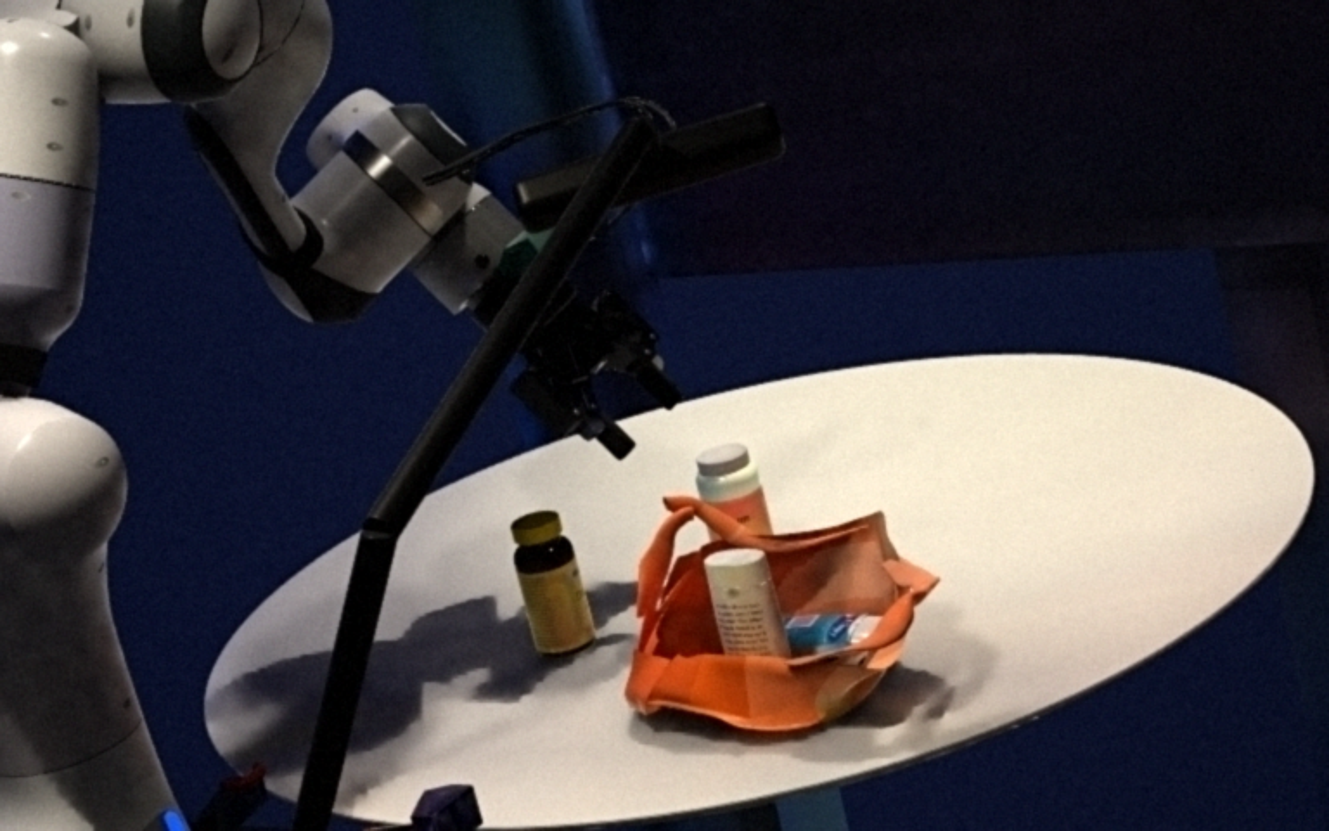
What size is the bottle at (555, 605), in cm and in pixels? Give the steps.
Physical size ~ 9.2 cm
Opposite edges: (540, 544), (569, 655)
Size in the image = sqrt((569 - 540)**2 + (655 - 544)**2) = 115 px
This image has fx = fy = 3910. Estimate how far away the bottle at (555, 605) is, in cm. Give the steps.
Distance = focal length * physical size / size in the image = 3910 * 9.2 / 115 = 312.8 cm
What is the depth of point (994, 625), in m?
2.908
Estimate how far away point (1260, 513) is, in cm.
299.6
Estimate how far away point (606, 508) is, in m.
3.354
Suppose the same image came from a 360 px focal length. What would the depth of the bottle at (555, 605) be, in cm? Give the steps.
Distance = focal length * physical size / size in the image = 360 * 9.2 / 115 = 28.8 cm
